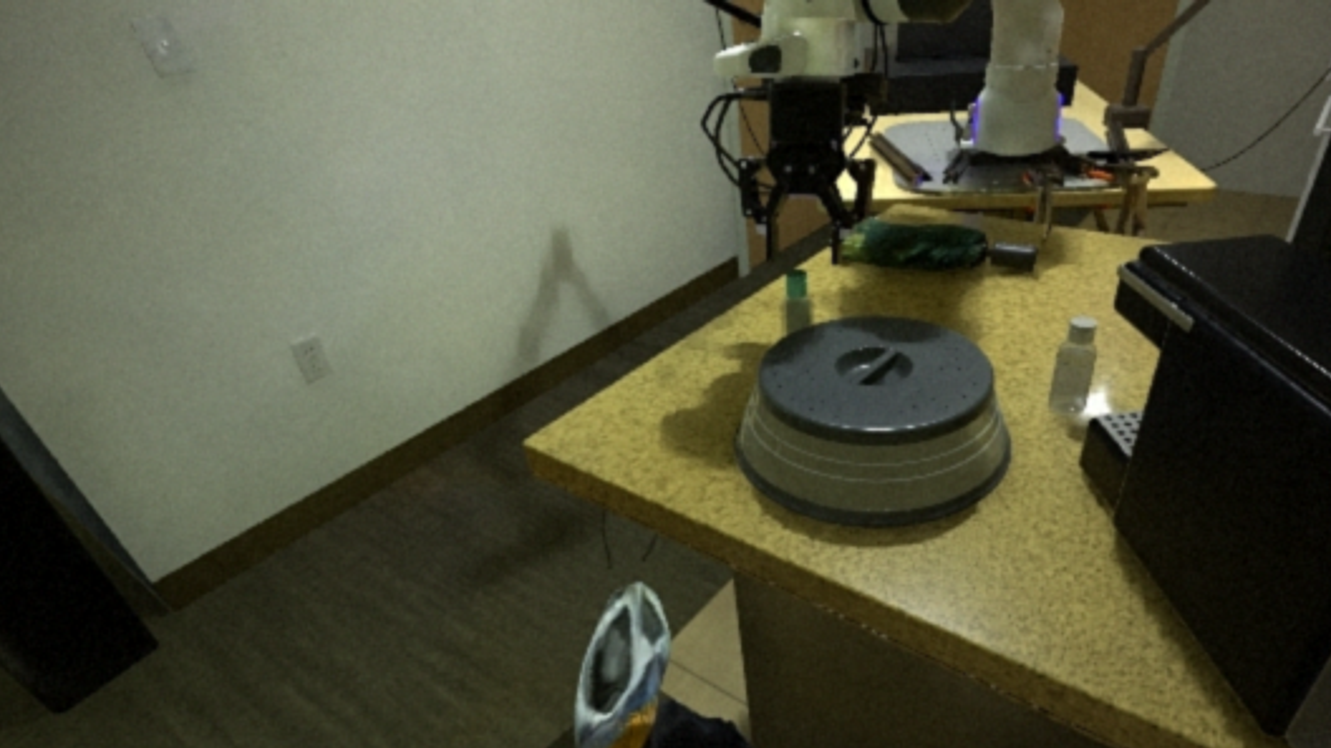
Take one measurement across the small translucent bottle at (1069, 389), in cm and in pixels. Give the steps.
Actual size ≈ 7.2 cm
Edges: (1064, 415), (1078, 345)
Size in the image = √((1078 − 1064)² + (415 − 345)²) = 71 px
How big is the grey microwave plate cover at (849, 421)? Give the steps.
Actual size ≈ 23.4 cm
Edges: (741, 421), (1003, 421)
Size in the image = 1003 − 741 = 262 px
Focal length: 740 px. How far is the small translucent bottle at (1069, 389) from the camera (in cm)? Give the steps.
Depth = focal length × actual size / size in the image = 740 × 7.2 / 71 = 75.0 cm
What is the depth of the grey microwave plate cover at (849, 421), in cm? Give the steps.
Depth = focal length × actual size / size in the image = 740 × 23.4 / 262 = 66.1 cm
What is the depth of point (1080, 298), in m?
0.952
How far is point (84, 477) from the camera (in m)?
1.579
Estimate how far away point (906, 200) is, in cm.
131.9
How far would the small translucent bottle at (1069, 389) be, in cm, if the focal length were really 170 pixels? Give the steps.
Depth = focal length × actual size / size in the image = 170 × 7.2 / 71 = 17.2 cm
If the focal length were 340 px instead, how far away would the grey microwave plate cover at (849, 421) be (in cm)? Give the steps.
Depth = focal length × actual size / size in the image = 340 × 23.4 / 262 = 30.4 cm
